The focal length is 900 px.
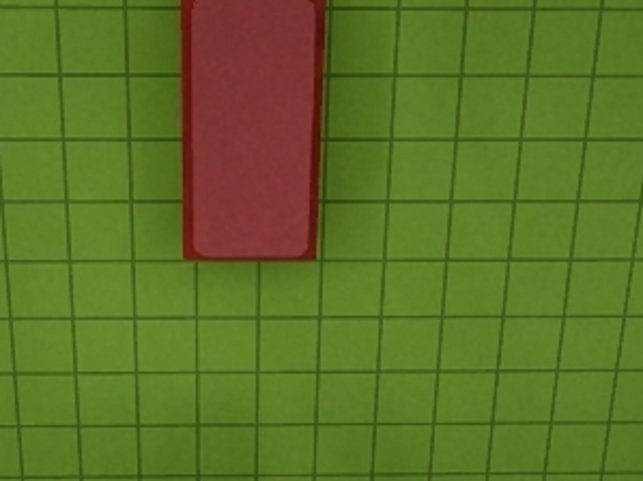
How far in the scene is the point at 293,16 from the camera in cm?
19.1

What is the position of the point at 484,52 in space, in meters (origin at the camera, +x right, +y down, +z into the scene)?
(0.039, -0.046, 0.222)

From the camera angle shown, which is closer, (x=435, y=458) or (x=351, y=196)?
(x=351, y=196)

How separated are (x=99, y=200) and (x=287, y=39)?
0.217ft

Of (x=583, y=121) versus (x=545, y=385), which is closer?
(x=583, y=121)

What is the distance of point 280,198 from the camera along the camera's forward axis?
204mm

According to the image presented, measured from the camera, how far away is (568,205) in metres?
0.238

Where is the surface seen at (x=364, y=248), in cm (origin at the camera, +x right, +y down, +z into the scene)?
(1.1, 0.2, 23.5)

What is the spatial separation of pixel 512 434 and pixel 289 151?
111mm

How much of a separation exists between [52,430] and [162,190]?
0.075 m

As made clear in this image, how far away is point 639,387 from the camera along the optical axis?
25.8 centimetres

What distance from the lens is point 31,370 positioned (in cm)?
23.6

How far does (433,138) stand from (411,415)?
0.255 ft

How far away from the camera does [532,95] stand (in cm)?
22.7

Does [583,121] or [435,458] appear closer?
[583,121]

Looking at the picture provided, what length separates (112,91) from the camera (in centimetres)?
21.5

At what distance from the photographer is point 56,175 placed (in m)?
0.220
